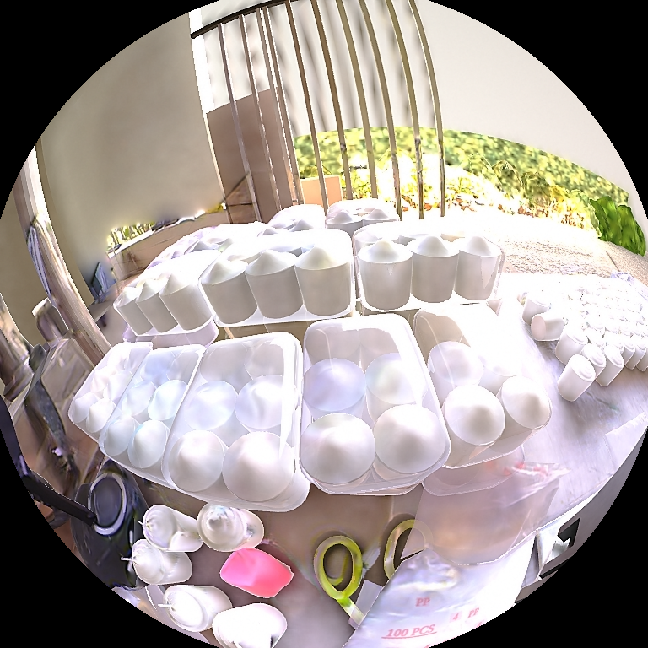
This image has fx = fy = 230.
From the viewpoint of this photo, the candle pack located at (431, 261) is 13.5 cm away.
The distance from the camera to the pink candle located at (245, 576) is 7.6 cm.
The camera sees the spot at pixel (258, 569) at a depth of 8.2 cm.
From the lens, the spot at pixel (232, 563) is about 8.4 cm away.
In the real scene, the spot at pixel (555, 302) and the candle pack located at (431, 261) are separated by 26.3 cm, point to point.
